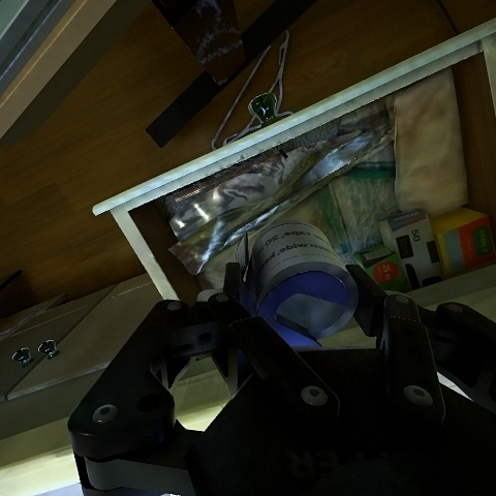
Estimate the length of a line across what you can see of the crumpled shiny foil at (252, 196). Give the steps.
Actual size: about 25.7 cm
Opposite edges: (173, 254), (334, 137)
Size in pixels = sqrt((334 - 173)^2 + (254 - 137)^2) = 199 px
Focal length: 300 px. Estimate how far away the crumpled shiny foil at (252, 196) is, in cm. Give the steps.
Distance from the camera = focal length * actual size / size in pixels = 300 * 25.7 / 199 = 38.7 cm
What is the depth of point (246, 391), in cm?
8.1
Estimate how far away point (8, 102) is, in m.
0.283
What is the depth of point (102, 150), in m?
1.097
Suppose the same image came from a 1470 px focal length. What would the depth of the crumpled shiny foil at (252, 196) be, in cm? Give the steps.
Distance from the camera = focal length * actual size / size in pixels = 1470 * 25.7 / 199 = 189.8 cm
